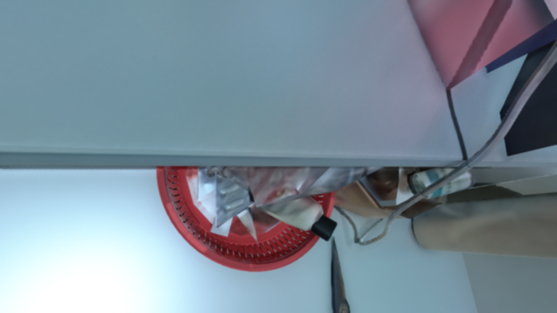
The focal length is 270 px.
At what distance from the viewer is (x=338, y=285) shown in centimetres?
30.8

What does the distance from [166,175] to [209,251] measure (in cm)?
7.1

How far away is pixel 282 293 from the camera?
0.287m

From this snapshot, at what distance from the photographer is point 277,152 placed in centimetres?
9.8

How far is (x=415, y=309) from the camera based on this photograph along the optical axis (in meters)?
0.356

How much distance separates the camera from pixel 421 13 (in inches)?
6.42

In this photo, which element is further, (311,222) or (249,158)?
(311,222)

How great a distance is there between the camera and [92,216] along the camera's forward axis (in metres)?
0.234

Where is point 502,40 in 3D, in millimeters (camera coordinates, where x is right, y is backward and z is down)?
(113, -136, -59)

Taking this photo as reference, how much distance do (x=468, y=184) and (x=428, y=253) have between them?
14.5 cm

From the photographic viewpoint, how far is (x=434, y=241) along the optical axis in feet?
1.201

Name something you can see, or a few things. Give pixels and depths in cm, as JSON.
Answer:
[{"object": "black scissors", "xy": [338, 296], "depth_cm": 30.4}, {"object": "grey-beige cable", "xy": [518, 106], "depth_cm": 12.0}]

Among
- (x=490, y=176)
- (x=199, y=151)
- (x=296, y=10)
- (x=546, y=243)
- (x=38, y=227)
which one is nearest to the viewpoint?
(x=199, y=151)

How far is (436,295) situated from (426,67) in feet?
1.176

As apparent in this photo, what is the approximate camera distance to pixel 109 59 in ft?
0.269

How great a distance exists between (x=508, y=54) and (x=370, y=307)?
29.6cm

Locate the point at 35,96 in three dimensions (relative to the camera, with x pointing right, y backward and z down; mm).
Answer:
(-64, -71, -16)

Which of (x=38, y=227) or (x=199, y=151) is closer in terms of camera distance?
(x=199, y=151)
